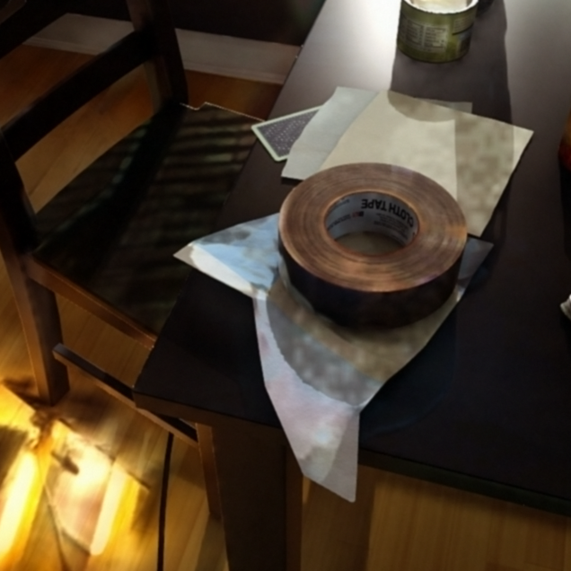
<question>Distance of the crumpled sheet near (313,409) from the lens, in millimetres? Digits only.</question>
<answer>607</answer>
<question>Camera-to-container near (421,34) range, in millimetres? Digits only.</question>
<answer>911</answer>
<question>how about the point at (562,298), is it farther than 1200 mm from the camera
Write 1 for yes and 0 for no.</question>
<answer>0</answer>
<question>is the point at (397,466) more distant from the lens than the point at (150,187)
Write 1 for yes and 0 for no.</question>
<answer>0</answer>
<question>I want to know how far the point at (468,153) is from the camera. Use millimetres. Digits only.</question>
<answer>820</answer>
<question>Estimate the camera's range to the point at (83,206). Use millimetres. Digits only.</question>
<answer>1210</answer>
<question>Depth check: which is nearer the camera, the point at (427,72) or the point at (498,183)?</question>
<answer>point at (498,183)</answer>
